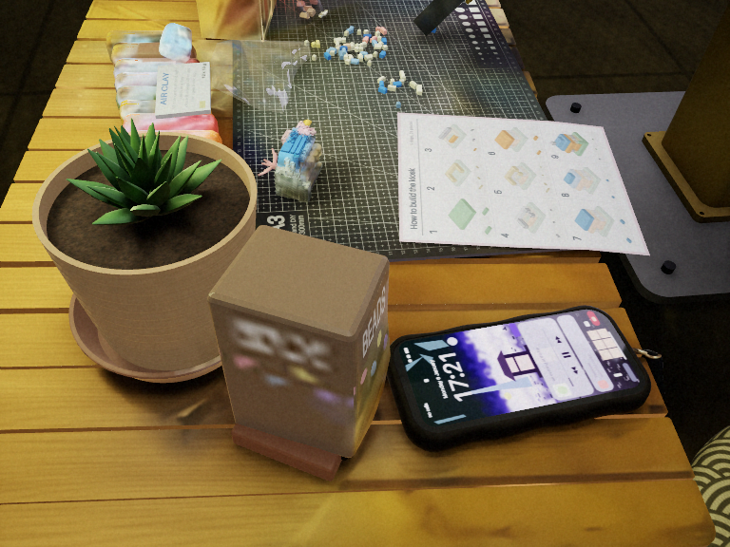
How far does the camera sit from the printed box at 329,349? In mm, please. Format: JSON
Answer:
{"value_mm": 305}
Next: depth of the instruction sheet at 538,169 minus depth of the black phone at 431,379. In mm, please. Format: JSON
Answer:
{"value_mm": 164}
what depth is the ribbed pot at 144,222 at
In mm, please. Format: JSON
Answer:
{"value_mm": 380}
